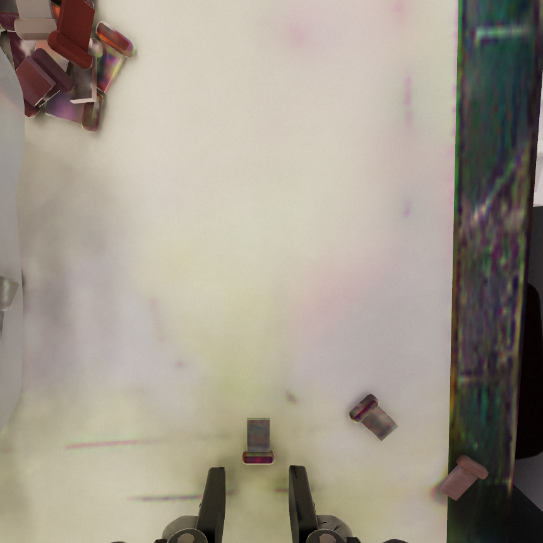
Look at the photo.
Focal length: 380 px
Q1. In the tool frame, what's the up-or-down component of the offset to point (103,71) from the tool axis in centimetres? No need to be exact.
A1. up 16 cm

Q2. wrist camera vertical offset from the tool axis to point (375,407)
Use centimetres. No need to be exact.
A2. up 3 cm

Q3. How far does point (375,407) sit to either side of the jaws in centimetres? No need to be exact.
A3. right 5 cm

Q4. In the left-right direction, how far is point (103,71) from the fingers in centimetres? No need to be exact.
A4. left 6 cm

